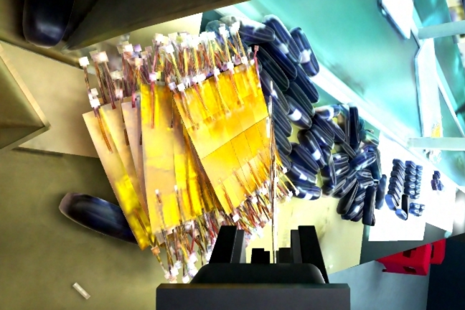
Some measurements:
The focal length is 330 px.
The large orange cable sheet near (214, 105) — how far ahead of the fingertips along the approach axis?
Options: 4.6 inches | 2.3 inches | 9.4 inches | 1.1 inches
9.4 inches
Robot: what's my move to pixel (100, 32) in my own frame, on all axes?
Options: right: 5.1 inches; up: 3.2 inches; forward: 6.2 inches | left: 5.1 inches; up: 3.2 inches; forward: 6.2 inches | right: 5.1 inches; down: 3.2 inches; forward: 6.2 inches | left: 5.1 inches; down: 3.2 inches; forward: 6.2 inches
left: 5.1 inches; up: 3.2 inches; forward: 6.2 inches
gripper axis vs pixel (149, 189): inside 2 inches?
Options: No | Yes
No
